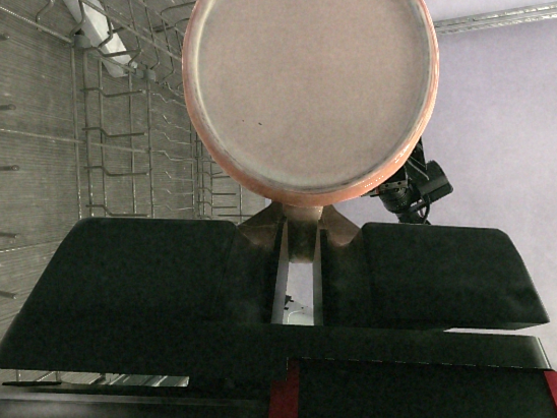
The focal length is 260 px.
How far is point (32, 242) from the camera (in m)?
0.28
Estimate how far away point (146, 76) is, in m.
0.36
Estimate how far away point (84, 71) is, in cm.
29.0
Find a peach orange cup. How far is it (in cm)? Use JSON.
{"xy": [303, 56], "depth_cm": 7.6}
